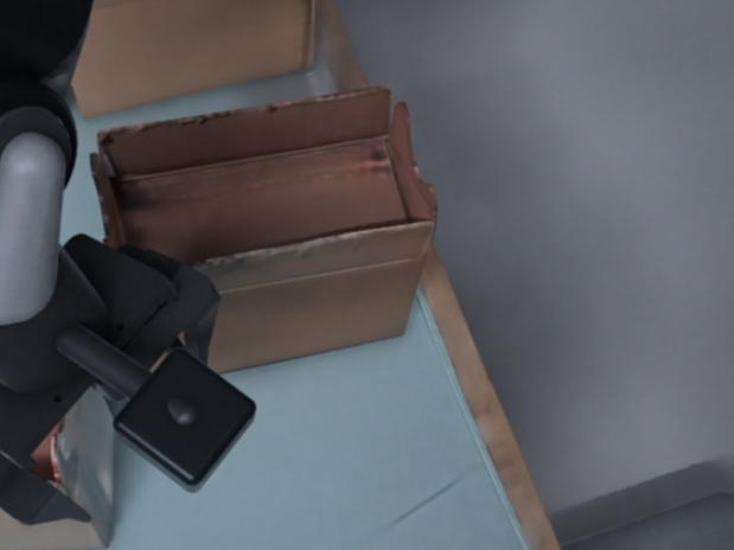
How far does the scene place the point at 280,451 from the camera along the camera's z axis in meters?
0.803

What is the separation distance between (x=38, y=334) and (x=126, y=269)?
65 mm

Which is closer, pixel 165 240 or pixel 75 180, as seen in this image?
pixel 165 240

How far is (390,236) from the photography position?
682 mm

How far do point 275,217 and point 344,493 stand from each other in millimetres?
222

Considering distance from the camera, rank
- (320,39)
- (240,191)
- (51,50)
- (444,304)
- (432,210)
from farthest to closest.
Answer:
(320,39), (444,304), (240,191), (432,210), (51,50)

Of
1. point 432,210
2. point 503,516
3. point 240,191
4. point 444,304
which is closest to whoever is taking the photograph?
point 432,210

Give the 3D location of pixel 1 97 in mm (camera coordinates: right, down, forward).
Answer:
(-128, -62, 363)

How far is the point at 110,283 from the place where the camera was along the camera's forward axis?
465 mm

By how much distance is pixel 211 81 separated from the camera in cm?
92.7

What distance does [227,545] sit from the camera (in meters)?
0.768

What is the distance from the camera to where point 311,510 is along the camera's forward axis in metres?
0.785

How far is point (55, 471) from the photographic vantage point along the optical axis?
0.595 metres

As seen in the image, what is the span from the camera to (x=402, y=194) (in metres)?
0.758

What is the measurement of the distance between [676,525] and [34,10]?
996 mm

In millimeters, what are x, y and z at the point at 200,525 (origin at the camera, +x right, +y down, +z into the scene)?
(-125, 188, 773)

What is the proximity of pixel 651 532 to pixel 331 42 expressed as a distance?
63.6 cm

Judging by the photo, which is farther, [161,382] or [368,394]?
[368,394]

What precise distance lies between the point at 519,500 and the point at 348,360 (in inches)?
6.83

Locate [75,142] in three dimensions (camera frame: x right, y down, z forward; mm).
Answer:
(-112, -51, 397)

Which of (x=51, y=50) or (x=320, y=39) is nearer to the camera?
(x=51, y=50)

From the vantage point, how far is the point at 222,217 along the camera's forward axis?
2.387 ft

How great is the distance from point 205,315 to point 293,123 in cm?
27.7
